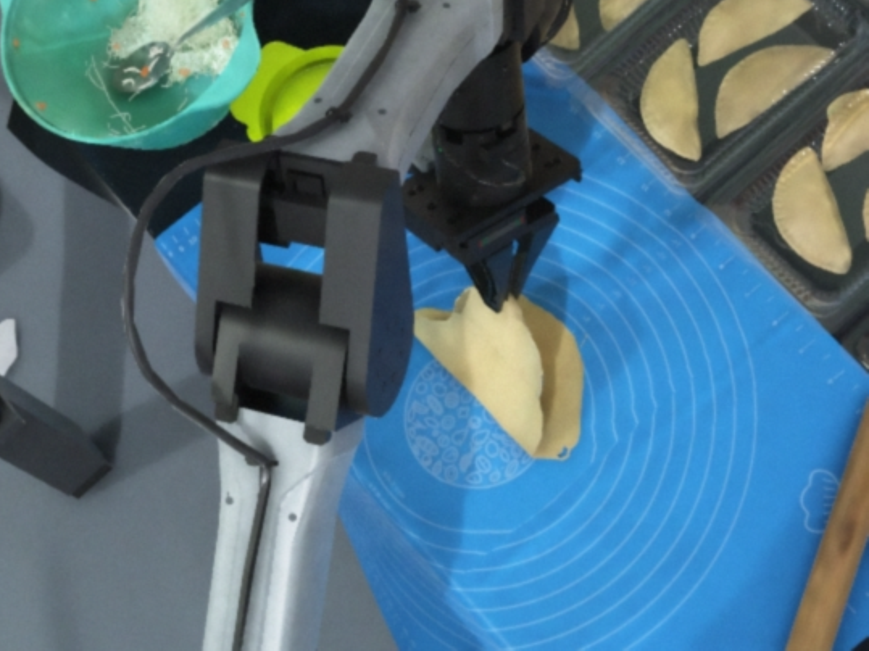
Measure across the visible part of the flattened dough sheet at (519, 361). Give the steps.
Real size ~ 11.3 cm
Opposite edges: (457, 298), (580, 424)
Apparent size = sqrt((580 - 457)**2 + (424 - 298)**2) = 176 px
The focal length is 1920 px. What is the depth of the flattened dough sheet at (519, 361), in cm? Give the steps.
Distance from the camera = focal length * real size / apparent size = 1920 * 11.3 / 176 = 123.3 cm
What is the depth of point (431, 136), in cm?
113.3
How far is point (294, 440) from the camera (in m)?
0.915
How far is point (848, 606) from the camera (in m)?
1.143
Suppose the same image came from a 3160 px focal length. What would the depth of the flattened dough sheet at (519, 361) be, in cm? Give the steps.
Distance from the camera = focal length * real size / apparent size = 3160 * 11.3 / 176 = 202.9 cm
